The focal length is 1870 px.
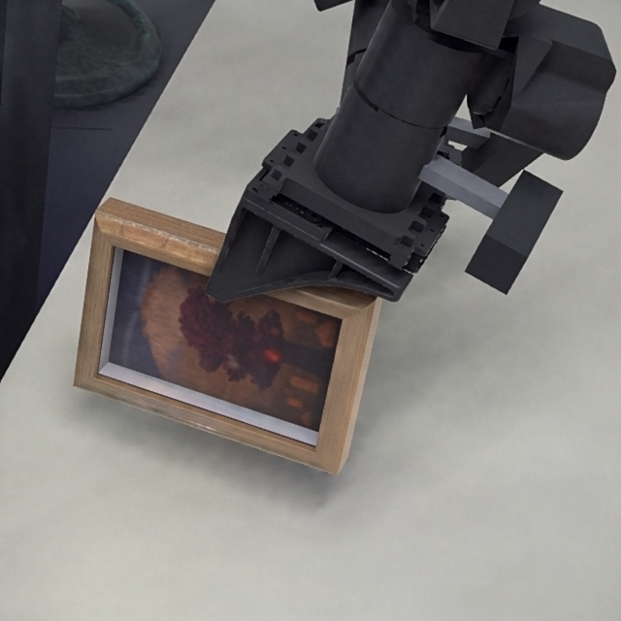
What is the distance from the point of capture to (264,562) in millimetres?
1083

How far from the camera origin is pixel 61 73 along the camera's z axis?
109.65 inches

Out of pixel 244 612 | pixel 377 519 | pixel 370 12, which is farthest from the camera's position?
pixel 370 12

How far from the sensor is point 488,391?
1233 mm

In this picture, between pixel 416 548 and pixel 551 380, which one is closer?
pixel 416 548

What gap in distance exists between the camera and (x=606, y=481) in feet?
3.881

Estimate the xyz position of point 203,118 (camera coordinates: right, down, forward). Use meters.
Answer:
(-0.082, -0.146, 1.427)

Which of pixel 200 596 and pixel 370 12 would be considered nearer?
pixel 200 596

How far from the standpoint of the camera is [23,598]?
1.033 m

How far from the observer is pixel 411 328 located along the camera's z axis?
1271 millimetres

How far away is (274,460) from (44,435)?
14.1 centimetres

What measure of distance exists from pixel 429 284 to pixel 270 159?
13.09 inches

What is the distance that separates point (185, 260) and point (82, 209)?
1.564 metres

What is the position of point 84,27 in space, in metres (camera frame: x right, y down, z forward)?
(-0.345, -0.433, 2.867)

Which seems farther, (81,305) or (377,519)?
(81,305)

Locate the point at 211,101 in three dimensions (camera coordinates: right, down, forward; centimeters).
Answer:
(-7.7, -16.2, 144.7)

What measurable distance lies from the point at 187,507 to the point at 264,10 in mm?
590

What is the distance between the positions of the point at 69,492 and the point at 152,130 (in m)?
0.388

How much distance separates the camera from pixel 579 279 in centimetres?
134.4

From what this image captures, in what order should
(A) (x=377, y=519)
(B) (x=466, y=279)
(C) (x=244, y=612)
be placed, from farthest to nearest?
(B) (x=466, y=279)
(A) (x=377, y=519)
(C) (x=244, y=612)

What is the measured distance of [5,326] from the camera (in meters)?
1.636

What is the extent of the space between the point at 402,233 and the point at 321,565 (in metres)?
0.219

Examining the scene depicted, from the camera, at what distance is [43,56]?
59.68 inches
